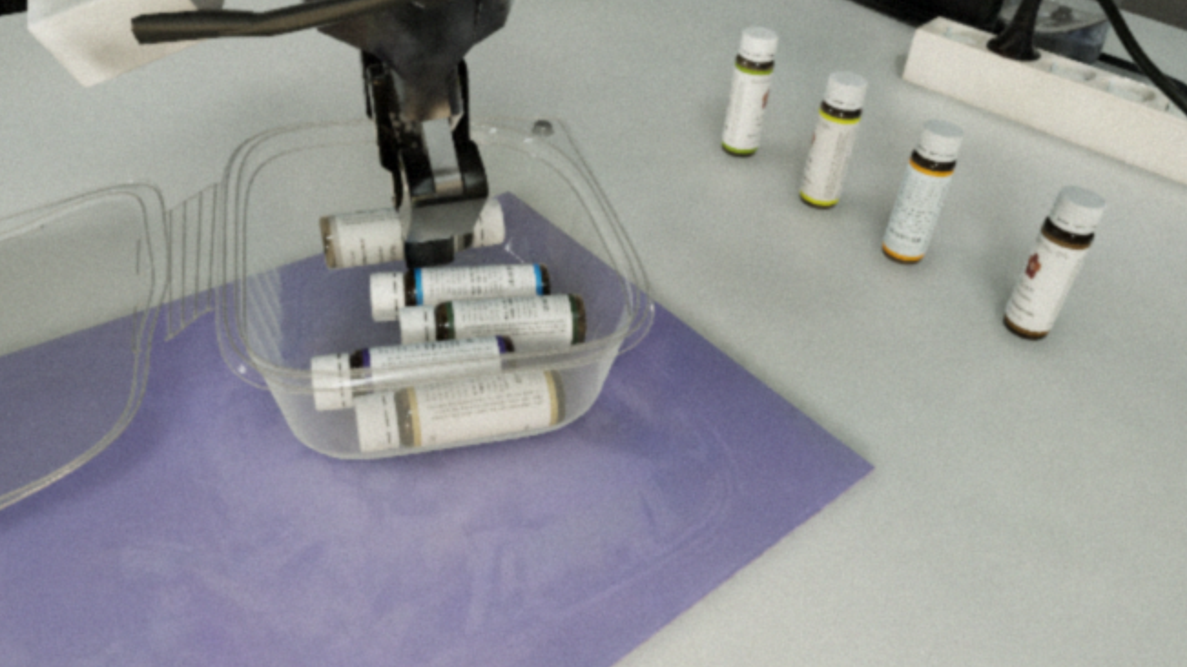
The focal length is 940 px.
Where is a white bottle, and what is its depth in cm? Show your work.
Position in the image: (343, 239)
Endpoints: (358, 211), (365, 264)
Span in the image = sqrt((365 - 358)**2 + (264 - 211)**2) = 53 px
True span ~ 2.3 cm
Distance = focal length * true span / span in the image = 940 * 2.3 / 53 = 40.8 cm
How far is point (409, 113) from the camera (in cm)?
32.1
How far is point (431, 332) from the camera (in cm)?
38.9
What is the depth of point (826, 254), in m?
0.518
